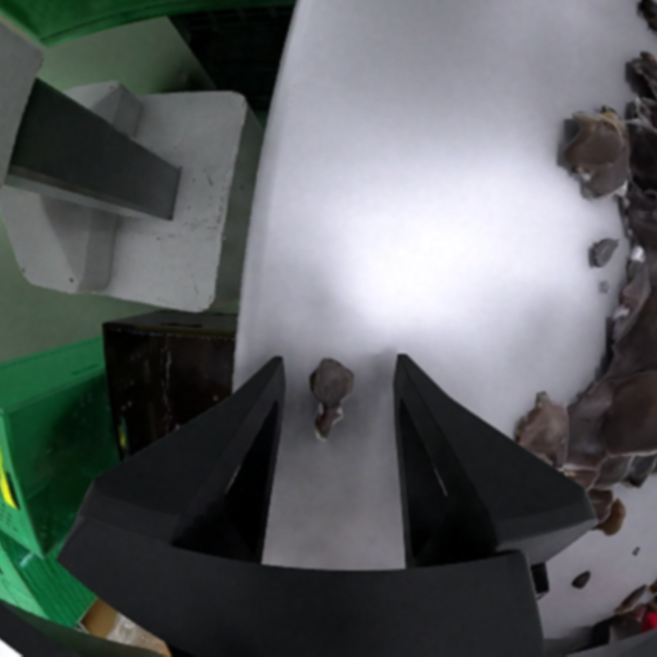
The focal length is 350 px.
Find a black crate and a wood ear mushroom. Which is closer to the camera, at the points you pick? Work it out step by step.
Black crate: pixel (138, 368), depth: about 80.1 cm
Wood ear mushroom: pixel (337, 387), depth: about 11.7 cm
Compare the depths: 11.7 < 80.1
Closer: wood ear mushroom
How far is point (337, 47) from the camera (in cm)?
12.0
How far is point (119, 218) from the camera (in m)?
0.69
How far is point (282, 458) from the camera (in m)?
0.13
